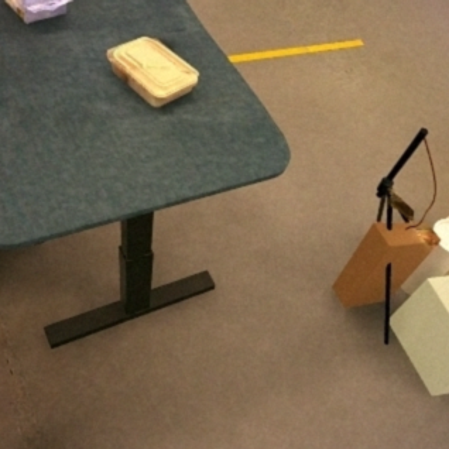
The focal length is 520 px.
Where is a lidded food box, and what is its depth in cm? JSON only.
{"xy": [143, 58], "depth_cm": 122.0}
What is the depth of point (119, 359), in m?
1.623
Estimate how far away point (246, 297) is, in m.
1.856
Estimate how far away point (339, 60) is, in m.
2.799
